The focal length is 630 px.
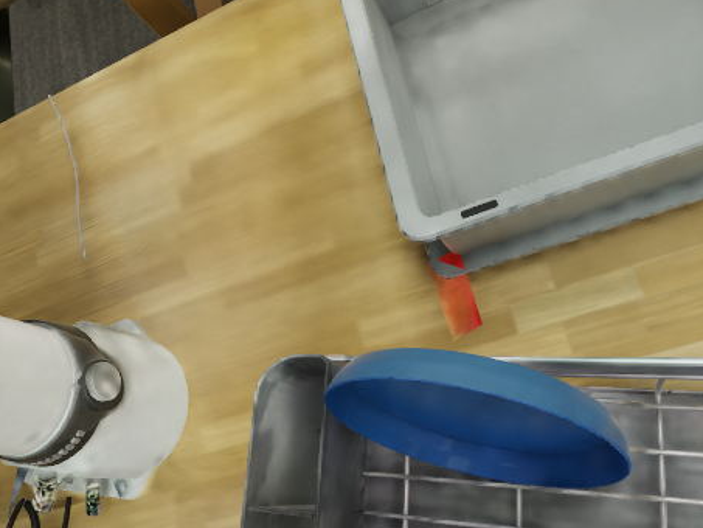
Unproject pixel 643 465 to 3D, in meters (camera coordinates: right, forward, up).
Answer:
(0.208, 0.454, -0.146)

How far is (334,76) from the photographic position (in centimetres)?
67.9

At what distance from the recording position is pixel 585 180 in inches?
16.97

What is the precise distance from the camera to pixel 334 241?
62.0cm

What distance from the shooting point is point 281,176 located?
664 millimetres

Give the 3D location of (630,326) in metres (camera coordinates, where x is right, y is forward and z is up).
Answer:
(0.218, 0.506, -0.052)

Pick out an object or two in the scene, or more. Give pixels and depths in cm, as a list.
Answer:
- dark blue plate [517, 430]: 41.2 cm
- grey storage bin [595, 17]: 59.4 cm
- red strip [464, 317]: 54.9 cm

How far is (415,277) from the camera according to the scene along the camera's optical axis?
0.580 m

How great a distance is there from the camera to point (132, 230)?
713mm

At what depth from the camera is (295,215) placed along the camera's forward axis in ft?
2.113

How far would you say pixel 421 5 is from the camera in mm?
638
